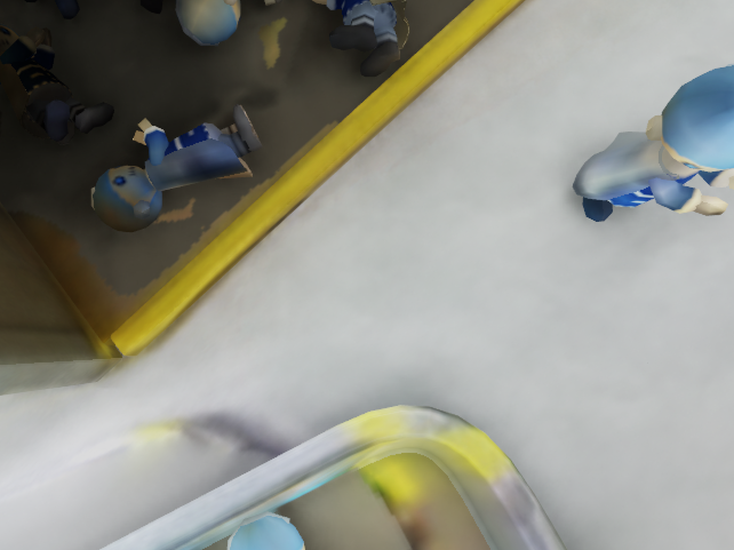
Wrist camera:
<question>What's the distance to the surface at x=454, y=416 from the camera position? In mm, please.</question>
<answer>~156 millimetres</answer>
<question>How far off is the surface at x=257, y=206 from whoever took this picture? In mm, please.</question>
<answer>~176 millimetres</answer>
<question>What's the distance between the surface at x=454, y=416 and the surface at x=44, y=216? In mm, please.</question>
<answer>~170 millimetres</answer>
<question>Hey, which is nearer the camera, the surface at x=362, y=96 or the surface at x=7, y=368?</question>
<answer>The surface at x=7, y=368</answer>
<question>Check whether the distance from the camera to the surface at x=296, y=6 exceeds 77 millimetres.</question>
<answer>Yep</answer>
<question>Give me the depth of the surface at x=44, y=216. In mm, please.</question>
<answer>~179 millimetres</answer>
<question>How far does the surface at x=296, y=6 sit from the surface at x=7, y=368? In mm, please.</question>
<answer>~163 millimetres</answer>
